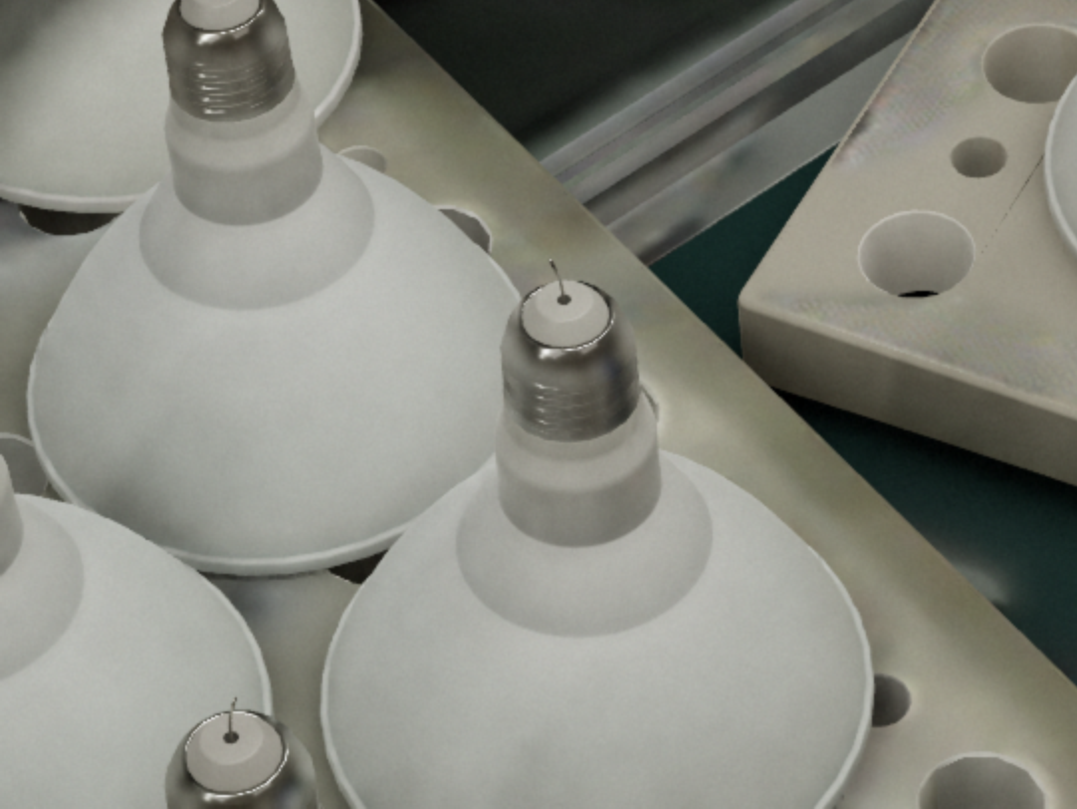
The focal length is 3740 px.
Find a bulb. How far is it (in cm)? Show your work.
Location: (574, 614)
Opposite edges: (419, 516), (859, 763)
Apparent size = √((859 − 419)² + (763 − 516)²) = 505 px
Real size ≈ 10.7 cm
Distance = focal length × real size ÷ apparent size = 3740 × 10.7 ÷ 505 = 79.2 cm
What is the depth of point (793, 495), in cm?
84.8
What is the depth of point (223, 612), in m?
0.815
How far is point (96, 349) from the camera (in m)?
0.843
